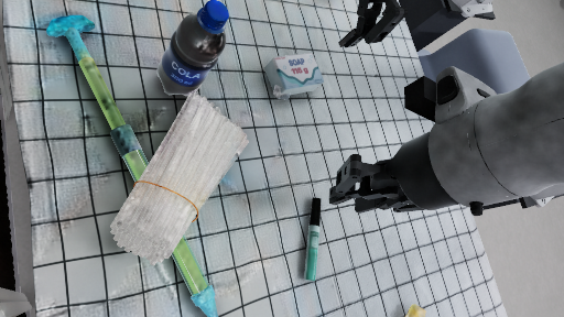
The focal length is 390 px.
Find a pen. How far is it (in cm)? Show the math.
Location: (310, 252)
Edges: (309, 280), (314, 225)
Apparent size = sqrt((314 - 309)**2 + (280 - 225)**2) = 55 px
Real size ~ 7.5 cm
Distance from the camera = focal length * real size / apparent size = 390 * 7.5 / 55 = 53.2 cm
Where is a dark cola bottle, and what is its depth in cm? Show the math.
Location: (195, 50)
Edges: (170, 41), (212, 68)
Apparent size = sqrt((212 - 170)**2 + (68 - 41)**2) = 50 px
Real size ~ 5.4 cm
Distance from the camera = focal length * real size / apparent size = 390 * 5.4 / 50 = 42.1 cm
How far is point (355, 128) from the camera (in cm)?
67.2
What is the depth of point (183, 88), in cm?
48.1
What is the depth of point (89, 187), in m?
0.434
